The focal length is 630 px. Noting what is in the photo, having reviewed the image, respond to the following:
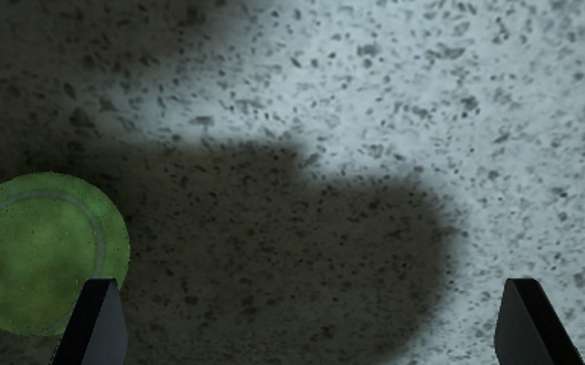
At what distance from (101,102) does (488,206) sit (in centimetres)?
17.6

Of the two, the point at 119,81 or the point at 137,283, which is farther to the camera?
the point at 137,283

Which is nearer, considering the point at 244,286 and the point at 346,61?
the point at 346,61

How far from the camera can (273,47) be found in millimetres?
243

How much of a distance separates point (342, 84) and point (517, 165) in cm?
8.8

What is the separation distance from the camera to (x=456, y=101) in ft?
0.849

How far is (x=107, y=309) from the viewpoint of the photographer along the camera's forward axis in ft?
0.441

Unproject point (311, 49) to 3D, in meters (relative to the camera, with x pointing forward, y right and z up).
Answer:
(0.244, 0.007, 0.051)

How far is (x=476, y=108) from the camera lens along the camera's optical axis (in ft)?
0.856

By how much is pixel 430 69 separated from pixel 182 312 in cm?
17.7

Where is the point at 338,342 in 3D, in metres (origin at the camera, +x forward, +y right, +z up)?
(0.346, 0.025, -0.087)

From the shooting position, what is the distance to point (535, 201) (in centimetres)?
29.0

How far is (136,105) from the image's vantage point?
0.843ft

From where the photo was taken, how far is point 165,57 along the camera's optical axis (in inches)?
9.63

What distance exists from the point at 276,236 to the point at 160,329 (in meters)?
0.089

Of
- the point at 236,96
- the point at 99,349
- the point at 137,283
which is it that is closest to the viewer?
the point at 99,349

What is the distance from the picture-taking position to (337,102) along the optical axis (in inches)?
10.16
